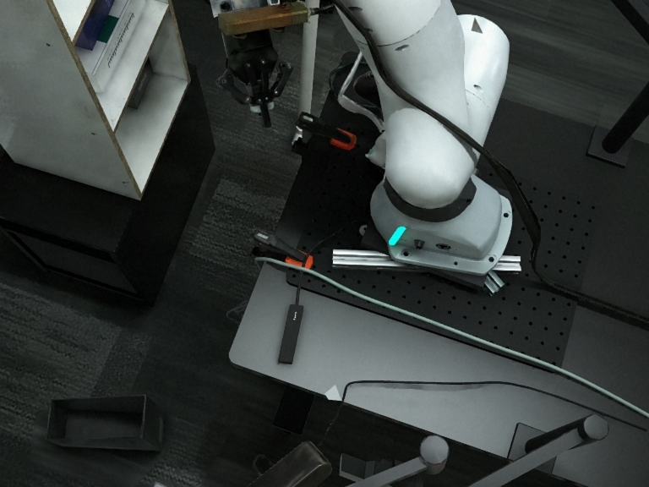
The small black box located at (x=139, y=92) sits 6.2 feet from the camera.
The distance from the camera to the black hub located at (x=286, y=359) is 4.4 feet.
The direct distance between pixel (x=565, y=141) and the black hub located at (x=286, y=359) works out to 2.0 feet.
As far as I can tell, the open-topped box located at (x=95, y=418) is 7.2 feet from the camera.
Depth-wise, pixel (x=209, y=87) exceeds pixel (x=572, y=440) by 4.7 feet.
The distance from the camera to pixel (x=282, y=180) comes out to 7.9 feet.
Pixel (x=629, y=67) is at a depth of 8.4 feet.
The camera depth at pixel (x=619, y=287) is 4.6 feet.
